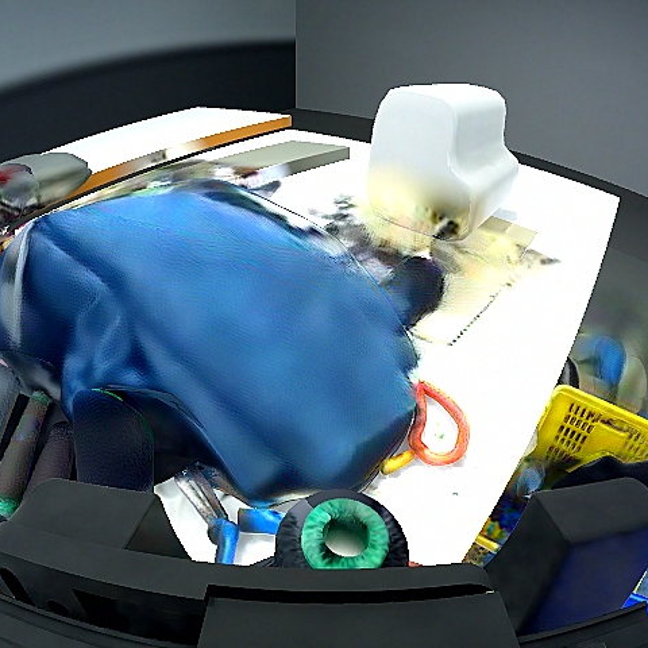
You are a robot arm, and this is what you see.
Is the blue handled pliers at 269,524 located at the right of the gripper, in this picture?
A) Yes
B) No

B) No

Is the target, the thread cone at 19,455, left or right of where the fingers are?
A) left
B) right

A) left

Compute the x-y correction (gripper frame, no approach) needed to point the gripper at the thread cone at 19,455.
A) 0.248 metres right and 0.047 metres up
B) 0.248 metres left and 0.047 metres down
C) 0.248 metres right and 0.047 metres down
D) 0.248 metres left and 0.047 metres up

B) 0.248 metres left and 0.047 metres down

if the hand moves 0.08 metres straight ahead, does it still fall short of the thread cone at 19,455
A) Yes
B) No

A) Yes

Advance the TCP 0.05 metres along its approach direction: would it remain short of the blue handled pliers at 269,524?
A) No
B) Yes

B) Yes

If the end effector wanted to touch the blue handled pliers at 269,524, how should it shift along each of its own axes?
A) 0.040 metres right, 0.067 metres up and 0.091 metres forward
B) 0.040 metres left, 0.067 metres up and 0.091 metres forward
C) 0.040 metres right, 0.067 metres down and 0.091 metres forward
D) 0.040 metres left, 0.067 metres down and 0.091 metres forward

D) 0.040 metres left, 0.067 metres down and 0.091 metres forward

